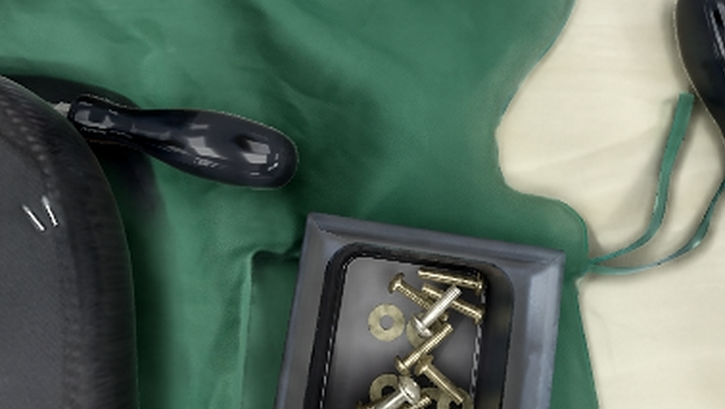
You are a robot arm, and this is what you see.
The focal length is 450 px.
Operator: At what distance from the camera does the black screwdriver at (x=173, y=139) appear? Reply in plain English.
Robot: The black screwdriver at (x=173, y=139) sits 20.5 cm from the camera.
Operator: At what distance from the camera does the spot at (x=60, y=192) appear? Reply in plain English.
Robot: The spot at (x=60, y=192) sits 18.4 cm from the camera.
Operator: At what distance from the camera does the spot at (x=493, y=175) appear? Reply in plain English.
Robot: The spot at (x=493, y=175) sits 22.3 cm from the camera.
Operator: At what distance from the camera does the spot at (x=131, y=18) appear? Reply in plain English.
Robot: The spot at (x=131, y=18) sits 24.8 cm from the camera.
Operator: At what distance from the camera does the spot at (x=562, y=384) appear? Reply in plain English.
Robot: The spot at (x=562, y=384) sits 21.0 cm from the camera.
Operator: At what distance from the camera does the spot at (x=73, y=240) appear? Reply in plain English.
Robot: The spot at (x=73, y=240) sits 18.4 cm from the camera.
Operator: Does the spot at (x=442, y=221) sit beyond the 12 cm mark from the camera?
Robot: Yes.
